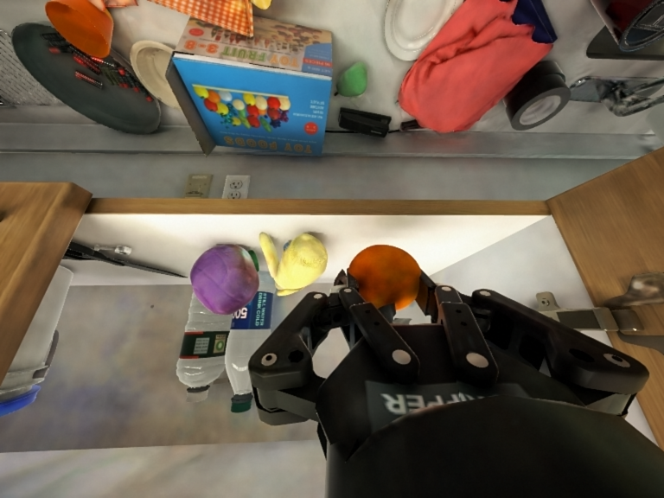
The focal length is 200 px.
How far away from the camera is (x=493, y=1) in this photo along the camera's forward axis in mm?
389

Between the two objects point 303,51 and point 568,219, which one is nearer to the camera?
point 568,219

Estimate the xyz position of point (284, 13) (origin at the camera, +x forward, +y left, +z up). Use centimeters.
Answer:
(42.4, 9.9, 49.6)

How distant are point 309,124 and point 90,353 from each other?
0.680 meters

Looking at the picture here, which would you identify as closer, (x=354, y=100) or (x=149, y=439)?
(x=149, y=439)

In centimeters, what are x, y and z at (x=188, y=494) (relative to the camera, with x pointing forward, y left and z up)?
(25.9, 18.4, -31.6)

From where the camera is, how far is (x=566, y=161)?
0.677 meters

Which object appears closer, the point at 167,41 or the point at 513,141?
the point at 167,41

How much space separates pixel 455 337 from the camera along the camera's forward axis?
0.078 meters

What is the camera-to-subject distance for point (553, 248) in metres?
0.198

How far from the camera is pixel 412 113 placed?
561 mm

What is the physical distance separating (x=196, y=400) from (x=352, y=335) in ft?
1.082

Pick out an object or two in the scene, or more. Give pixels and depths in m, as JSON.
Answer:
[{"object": "ribbed water bottle", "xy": [210, 326], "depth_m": 0.313}, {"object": "dark grey pan", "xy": [47, 72], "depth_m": 0.505}, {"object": "purple plush", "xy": [228, 293], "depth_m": 0.228}, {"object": "pink cloth", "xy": [448, 93], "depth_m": 0.517}, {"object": "yellow plush toy", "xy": [306, 256], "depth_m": 0.207}, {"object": "toy fruit set box", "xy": [233, 92], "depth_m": 0.402}]

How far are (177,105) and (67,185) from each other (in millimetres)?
563

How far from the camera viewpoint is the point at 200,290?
22.4cm

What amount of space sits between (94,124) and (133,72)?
31.3 cm

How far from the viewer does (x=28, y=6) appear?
409mm

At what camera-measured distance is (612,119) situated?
2.166 feet
